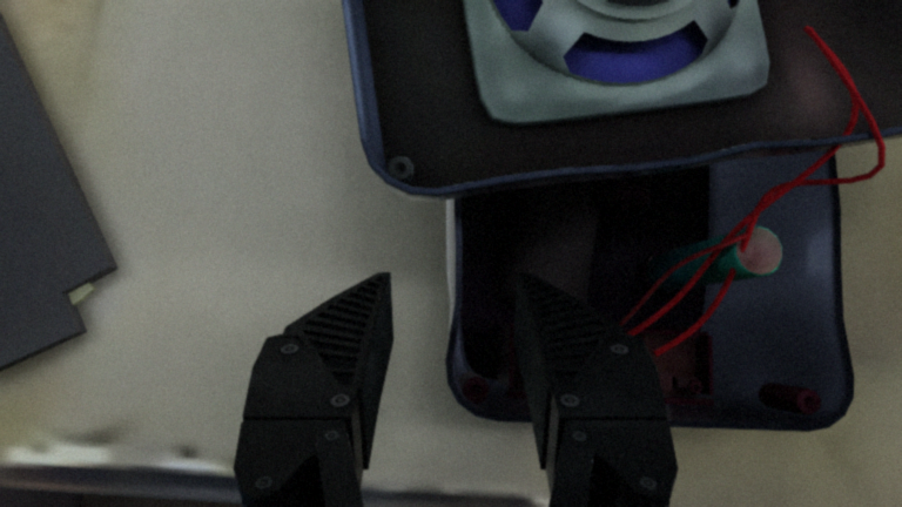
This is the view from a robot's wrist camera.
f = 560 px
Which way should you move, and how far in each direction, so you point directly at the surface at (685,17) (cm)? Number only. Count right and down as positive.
7.0, -9.4
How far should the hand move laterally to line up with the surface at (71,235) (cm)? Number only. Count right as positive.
-17.5
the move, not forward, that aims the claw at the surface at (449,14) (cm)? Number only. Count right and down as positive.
-0.1, -9.5
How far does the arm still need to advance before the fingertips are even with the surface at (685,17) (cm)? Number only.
0.9
